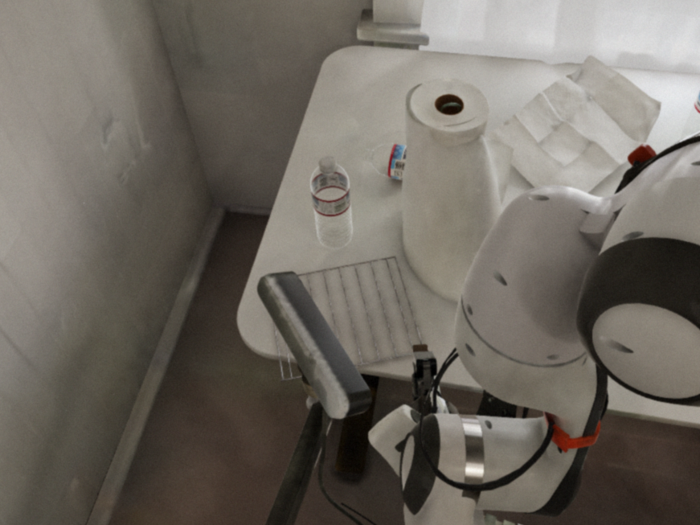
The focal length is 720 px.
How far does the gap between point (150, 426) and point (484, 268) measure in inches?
61.41

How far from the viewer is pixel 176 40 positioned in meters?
1.81

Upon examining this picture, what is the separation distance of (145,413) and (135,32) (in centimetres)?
96.5

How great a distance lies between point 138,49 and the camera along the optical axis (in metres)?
1.69

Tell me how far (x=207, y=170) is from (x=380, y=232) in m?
1.05

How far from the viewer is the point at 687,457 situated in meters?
1.79

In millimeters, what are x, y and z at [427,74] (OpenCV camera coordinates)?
(166, -405, 1546)

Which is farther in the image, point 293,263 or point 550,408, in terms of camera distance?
point 293,263

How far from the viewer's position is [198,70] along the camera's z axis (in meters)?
1.88

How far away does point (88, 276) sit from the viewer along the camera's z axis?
1604mm

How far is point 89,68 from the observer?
1490mm

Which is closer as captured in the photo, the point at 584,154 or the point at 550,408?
the point at 550,408

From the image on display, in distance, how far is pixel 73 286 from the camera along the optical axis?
1549mm

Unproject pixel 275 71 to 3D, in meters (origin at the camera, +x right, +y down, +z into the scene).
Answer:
(-0.191, -0.488, 1.831)

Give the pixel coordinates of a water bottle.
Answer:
(326,196)

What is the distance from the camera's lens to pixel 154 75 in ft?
5.86

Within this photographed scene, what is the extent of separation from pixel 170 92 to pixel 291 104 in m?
0.32

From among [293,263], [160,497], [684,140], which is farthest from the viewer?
[160,497]
